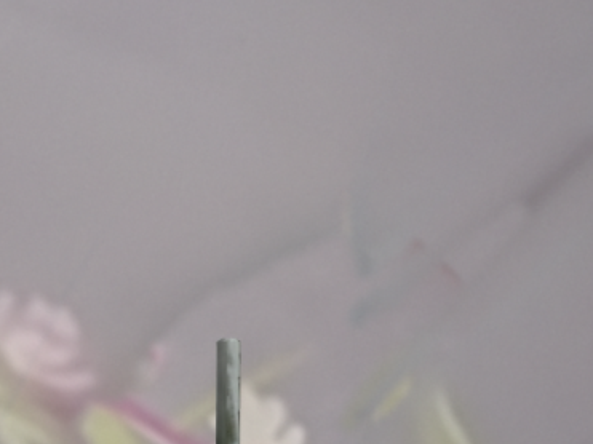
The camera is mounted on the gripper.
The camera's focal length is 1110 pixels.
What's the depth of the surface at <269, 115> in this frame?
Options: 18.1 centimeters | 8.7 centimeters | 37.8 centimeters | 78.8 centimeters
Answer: 18.1 centimeters
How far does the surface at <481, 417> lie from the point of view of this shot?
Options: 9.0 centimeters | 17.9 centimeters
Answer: 17.9 centimeters
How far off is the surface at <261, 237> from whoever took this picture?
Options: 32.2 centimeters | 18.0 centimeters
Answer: 18.0 centimeters
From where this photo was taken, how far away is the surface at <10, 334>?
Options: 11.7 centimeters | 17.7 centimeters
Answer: 17.7 centimeters
